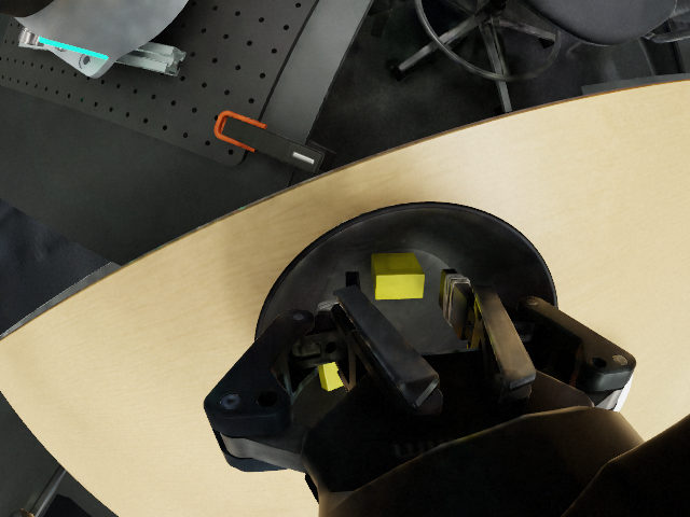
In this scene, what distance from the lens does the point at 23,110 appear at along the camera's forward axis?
24.5 centimetres

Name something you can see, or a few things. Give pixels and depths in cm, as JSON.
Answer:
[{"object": "yellow block", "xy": [404, 276], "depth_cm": 17.5}, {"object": "chair", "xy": [594, 23], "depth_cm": 29.0}]

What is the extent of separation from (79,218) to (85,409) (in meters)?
0.236

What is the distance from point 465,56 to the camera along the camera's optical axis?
101.0cm

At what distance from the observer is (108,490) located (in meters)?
0.348

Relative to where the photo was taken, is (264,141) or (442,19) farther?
(442,19)

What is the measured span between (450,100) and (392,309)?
1.119m

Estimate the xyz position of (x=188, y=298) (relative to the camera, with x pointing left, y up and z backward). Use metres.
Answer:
(0.117, -0.030, -0.221)

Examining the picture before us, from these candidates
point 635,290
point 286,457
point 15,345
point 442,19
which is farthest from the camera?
point 442,19

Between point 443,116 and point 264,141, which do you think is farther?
point 443,116

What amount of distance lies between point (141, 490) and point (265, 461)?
48.5 cm

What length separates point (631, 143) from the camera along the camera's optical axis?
179 millimetres

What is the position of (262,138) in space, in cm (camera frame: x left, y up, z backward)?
(6.7, 9.8, -24.5)

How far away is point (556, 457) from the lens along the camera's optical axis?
31mm

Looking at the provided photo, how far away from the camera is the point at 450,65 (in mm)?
1025

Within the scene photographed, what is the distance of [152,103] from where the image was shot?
25.3 cm

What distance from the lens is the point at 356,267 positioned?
20.9 cm

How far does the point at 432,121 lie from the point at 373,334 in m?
1.183
